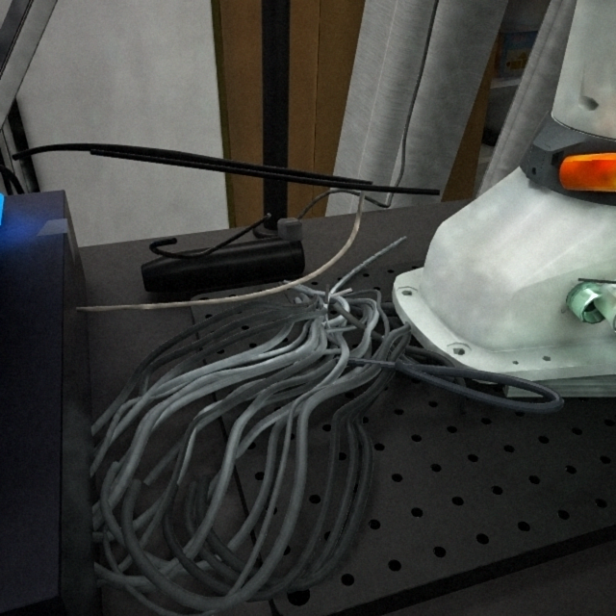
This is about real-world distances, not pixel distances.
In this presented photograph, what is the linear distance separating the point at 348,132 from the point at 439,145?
1.062 feet

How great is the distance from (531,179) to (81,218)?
1342 millimetres

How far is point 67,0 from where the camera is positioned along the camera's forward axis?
1258 mm

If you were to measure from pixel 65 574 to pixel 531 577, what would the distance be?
23.0cm

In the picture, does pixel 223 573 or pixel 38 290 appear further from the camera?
pixel 38 290

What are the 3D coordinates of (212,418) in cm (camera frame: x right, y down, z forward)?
(-6.0, 6.9, 36.5)

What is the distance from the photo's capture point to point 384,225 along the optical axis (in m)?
0.676

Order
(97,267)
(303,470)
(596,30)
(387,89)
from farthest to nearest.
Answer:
(387,89) → (97,267) → (596,30) → (303,470)

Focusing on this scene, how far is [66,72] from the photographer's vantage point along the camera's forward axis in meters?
1.325

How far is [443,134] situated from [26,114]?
94.4 cm

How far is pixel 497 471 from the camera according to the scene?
344 mm

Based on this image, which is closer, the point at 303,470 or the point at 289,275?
the point at 303,470

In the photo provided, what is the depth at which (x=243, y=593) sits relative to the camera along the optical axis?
0.273 metres

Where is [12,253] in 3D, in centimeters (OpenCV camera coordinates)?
(-20.9, -3.8, 41.1)

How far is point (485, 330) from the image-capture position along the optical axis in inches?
15.23

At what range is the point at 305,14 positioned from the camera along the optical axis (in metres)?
1.656

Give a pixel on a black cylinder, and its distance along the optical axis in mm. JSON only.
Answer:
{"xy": [285, 256], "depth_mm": 545}

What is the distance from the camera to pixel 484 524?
31.3 cm
